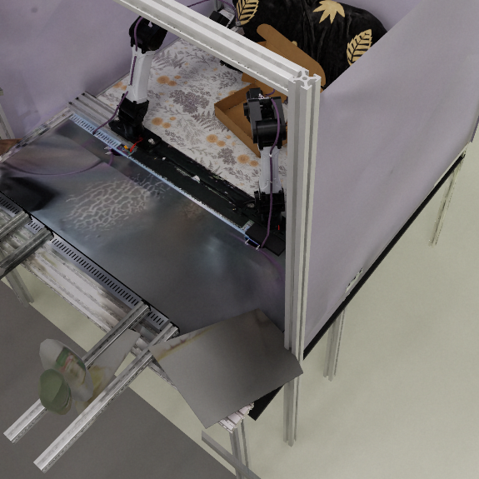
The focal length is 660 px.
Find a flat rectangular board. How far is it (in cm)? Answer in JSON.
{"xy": [214, 385], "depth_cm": 173.9}
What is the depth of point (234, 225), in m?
2.094
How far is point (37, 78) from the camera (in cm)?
224.5
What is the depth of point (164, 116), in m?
2.396
